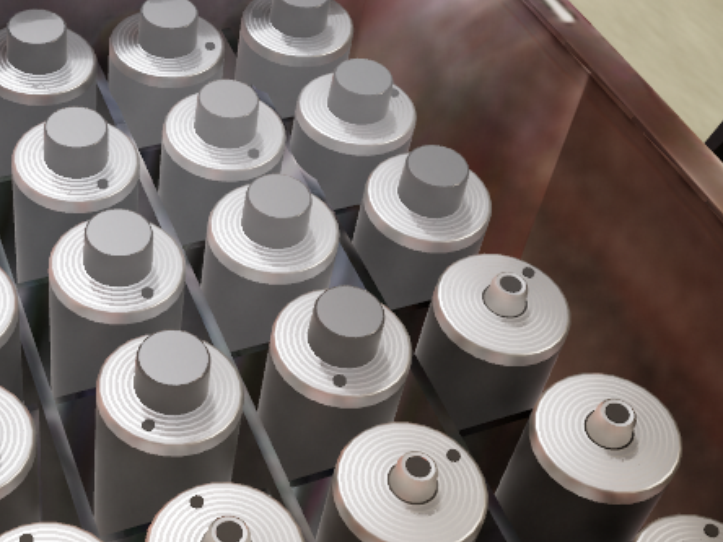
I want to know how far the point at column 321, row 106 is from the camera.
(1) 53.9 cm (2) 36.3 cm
(2)
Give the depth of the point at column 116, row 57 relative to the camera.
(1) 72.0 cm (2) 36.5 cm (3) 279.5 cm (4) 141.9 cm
(2)
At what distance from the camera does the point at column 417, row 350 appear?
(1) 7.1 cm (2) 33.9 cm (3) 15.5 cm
(2)
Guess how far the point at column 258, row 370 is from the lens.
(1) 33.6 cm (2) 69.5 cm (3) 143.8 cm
(1)
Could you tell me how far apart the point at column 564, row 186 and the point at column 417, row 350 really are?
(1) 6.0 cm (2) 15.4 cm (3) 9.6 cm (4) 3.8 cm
(1)
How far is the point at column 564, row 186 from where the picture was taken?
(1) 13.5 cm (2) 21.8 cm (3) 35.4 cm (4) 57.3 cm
(3)
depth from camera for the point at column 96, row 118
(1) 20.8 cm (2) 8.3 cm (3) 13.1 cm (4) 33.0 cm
(4)
